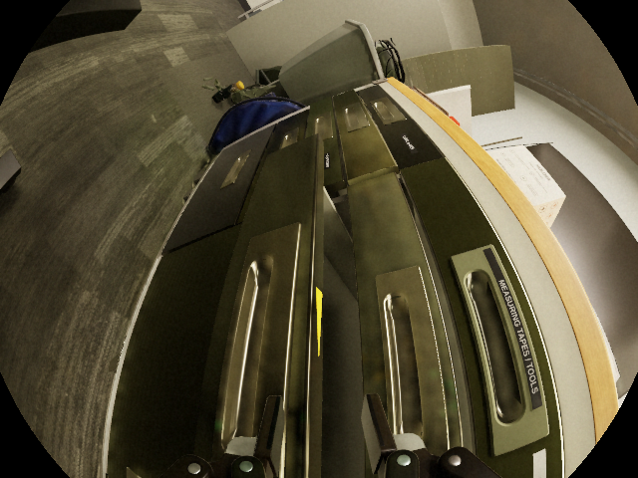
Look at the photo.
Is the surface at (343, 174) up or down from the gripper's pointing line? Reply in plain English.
To aim directly at the surface at (343, 174), the end effector must shift, in its own frame, up.

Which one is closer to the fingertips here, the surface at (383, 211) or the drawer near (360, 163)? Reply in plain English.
Of the two candidates, the surface at (383, 211) and the drawer near (360, 163), the one nearest the TCP is the surface at (383, 211).

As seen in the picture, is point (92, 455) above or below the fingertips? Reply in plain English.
In the picture, point (92, 455) is below the fingertips.

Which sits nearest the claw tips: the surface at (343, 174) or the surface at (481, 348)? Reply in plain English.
The jaws are nearer to one of the surface at (343, 174) and the surface at (481, 348), namely the surface at (481, 348).

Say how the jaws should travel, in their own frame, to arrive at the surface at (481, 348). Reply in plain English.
The TCP reaches the surface at (481, 348) after a tool-frame translation of 0.139 m to the right, 0.018 m down and 0.055 m forward.

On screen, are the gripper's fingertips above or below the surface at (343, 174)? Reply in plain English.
The gripper's fingertips appear below the surface at (343, 174) in the 2D image.

